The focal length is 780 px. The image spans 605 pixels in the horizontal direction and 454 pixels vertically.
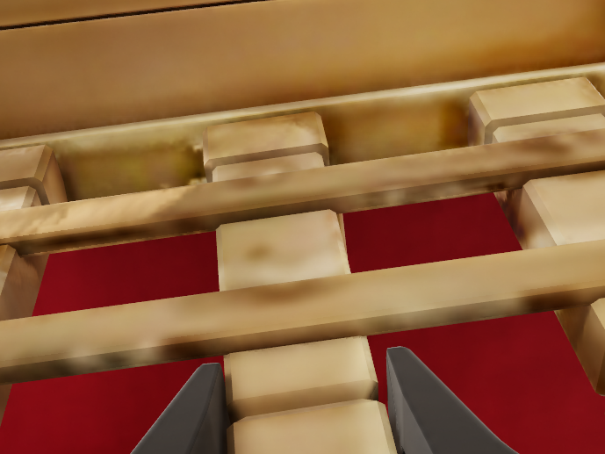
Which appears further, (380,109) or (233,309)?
(380,109)

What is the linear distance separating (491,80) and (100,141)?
87 millimetres

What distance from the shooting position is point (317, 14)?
174 millimetres

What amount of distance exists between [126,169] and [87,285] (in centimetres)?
10.9

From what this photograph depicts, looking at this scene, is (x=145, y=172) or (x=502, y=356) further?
(x=502, y=356)

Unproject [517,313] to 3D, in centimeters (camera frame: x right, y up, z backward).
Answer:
(3.2, -1.3, -11.8)

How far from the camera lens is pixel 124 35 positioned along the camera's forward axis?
0.172 meters

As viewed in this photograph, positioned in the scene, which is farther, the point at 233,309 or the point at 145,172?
the point at 145,172

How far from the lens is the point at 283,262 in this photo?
0.433 ft

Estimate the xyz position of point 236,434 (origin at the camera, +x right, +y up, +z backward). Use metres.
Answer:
(-0.009, -0.028, -0.106)

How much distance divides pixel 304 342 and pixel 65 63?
0.093 m

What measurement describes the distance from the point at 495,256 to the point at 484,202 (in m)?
0.138

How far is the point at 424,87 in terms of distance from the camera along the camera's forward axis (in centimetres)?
17.6

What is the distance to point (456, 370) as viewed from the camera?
0.918ft

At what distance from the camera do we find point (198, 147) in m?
0.169

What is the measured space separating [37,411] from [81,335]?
0.605ft

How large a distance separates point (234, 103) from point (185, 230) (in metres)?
0.048

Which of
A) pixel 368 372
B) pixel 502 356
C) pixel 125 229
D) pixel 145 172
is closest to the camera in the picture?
pixel 368 372

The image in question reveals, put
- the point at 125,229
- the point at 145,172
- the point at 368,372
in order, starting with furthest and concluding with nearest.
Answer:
the point at 145,172 → the point at 125,229 → the point at 368,372

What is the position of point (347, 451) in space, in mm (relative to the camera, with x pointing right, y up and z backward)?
(6, -29, -103)

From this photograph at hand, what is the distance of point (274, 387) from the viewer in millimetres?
112

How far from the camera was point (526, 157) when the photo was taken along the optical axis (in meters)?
0.144

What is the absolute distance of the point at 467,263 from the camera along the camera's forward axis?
122 mm
